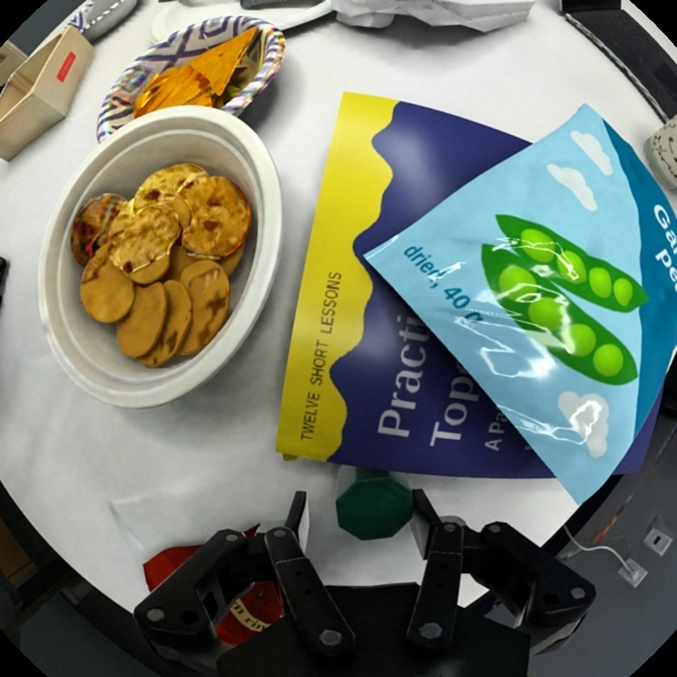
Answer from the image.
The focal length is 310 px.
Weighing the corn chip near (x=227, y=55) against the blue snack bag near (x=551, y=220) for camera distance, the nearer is the blue snack bag.
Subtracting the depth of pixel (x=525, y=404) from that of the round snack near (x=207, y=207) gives fifty-three millimetres.
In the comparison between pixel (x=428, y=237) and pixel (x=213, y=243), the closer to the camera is pixel (x=428, y=237).
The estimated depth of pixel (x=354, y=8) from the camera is one hundred forty-one millimetres.
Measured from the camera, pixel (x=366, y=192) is one hundred twenty-seven millimetres away.
